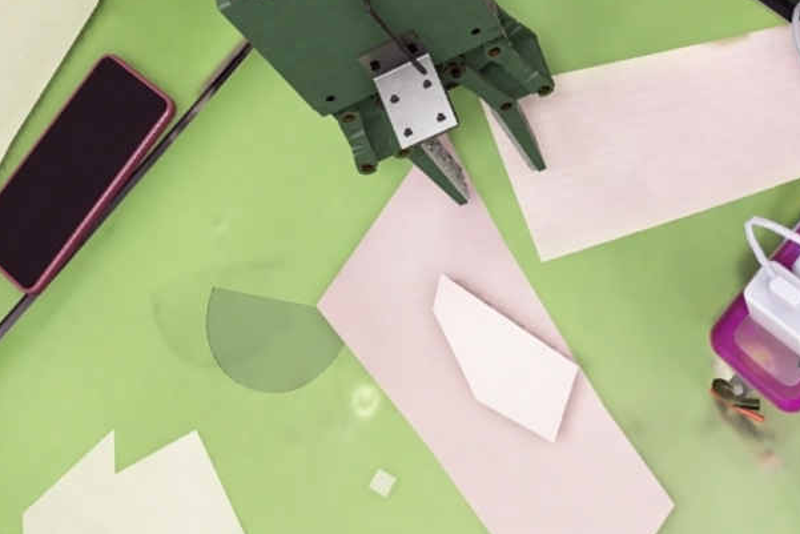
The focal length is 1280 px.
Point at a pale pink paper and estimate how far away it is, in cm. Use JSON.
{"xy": [549, 444], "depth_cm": 68.1}
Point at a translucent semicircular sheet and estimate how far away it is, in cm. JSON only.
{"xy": [250, 352], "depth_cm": 75.2}
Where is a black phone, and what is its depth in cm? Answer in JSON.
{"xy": [28, 256], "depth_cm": 81.8}
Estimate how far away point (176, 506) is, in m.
0.740
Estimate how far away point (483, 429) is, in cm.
69.6
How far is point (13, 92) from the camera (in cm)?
85.8
